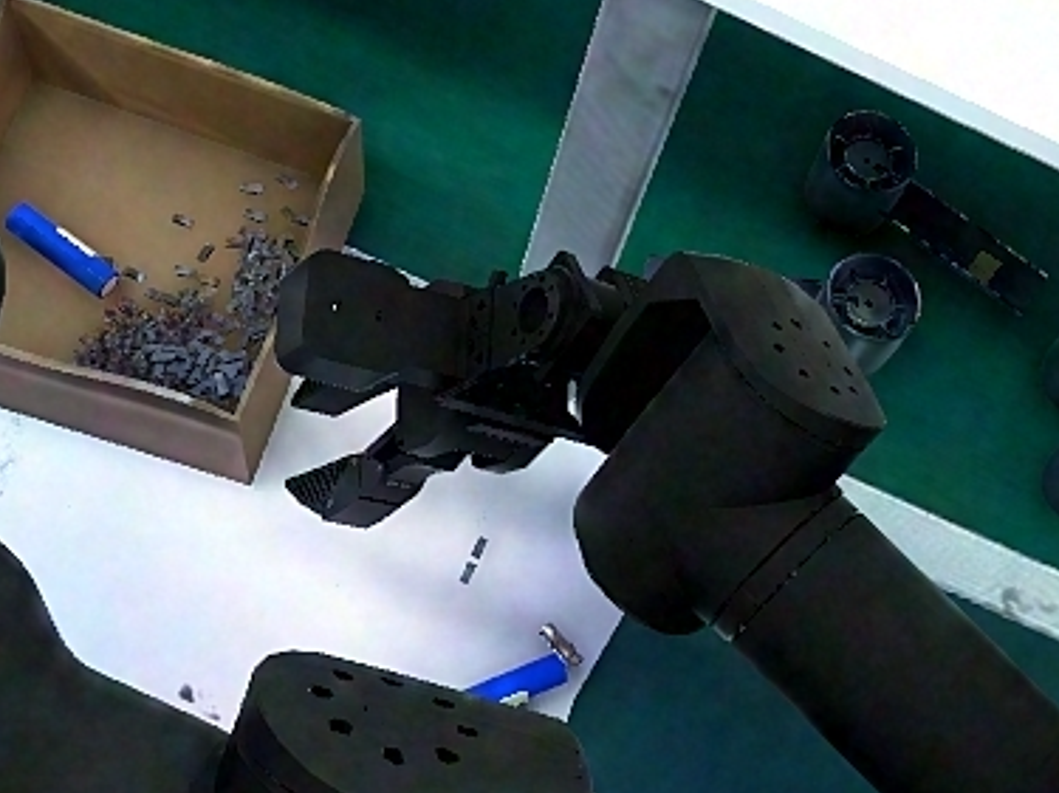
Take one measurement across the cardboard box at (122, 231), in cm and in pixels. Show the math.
Real size ≈ 22.7 cm
Opposite edges: (54, 425), (186, 51)
Apparent size = √((186 − 54)² + (425 − 51)²) = 397 px
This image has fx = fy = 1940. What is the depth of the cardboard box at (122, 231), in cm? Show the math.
Depth = focal length × real size / apparent size = 1940 × 22.7 / 397 = 110.9 cm
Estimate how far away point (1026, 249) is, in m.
1.313
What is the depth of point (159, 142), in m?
1.174
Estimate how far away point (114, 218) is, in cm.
114.9
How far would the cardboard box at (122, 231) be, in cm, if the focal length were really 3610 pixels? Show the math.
Depth = focal length × real size / apparent size = 3610 × 22.7 / 397 = 206.4 cm
